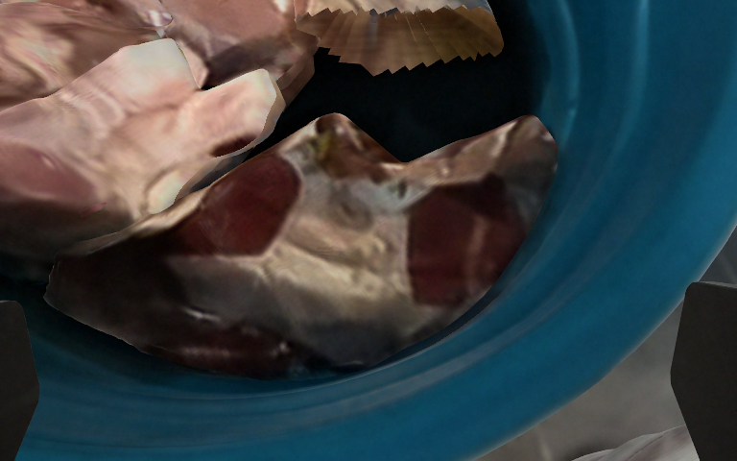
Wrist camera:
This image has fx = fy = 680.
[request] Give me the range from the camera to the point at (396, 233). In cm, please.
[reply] The depth is 28.5cm.
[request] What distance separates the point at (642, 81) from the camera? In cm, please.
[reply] Looks like 25.8cm.
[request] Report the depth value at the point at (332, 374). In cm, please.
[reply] Looks like 27.2cm.
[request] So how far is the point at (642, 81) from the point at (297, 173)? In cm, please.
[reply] It's about 14.2cm.
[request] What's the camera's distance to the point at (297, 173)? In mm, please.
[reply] About 288mm from the camera.
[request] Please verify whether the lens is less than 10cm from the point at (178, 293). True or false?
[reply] false
